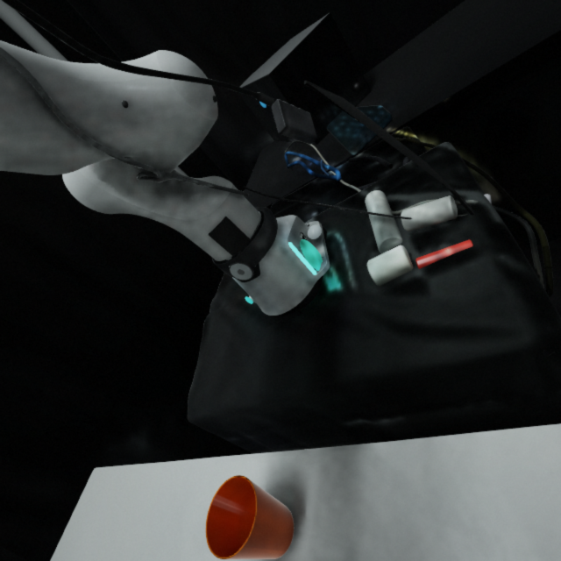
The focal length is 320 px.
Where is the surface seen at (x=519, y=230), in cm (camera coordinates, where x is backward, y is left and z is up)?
(-117.8, -87.5, 18.1)

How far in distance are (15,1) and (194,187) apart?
291mm

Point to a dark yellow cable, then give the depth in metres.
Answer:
(540, 229), 0.428 metres

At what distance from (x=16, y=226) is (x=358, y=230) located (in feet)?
3.48

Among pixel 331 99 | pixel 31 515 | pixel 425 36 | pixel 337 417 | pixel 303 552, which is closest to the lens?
pixel 303 552

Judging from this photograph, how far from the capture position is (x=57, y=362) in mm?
972

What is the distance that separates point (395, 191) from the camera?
58.3 centimetres

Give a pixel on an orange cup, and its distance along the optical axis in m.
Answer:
(240, 530), 0.400 m

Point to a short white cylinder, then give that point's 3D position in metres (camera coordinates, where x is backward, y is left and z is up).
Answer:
(388,269), at (-0.449, -0.151, 0.015)

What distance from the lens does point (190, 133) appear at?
1.292 ft

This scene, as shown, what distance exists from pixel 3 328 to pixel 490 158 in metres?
1.52

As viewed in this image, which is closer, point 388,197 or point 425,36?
point 388,197

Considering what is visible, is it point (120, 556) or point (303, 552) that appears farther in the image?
point (120, 556)

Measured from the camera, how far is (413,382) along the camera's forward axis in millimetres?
392

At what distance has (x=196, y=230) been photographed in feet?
1.54

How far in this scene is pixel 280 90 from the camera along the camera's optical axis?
116.8 centimetres

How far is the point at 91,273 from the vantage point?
45.05 inches

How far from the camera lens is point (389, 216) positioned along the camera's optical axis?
48.2 cm

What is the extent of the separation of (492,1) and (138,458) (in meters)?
1.91

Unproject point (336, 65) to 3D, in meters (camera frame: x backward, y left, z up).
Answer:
(-1.194, -0.207, 0.799)
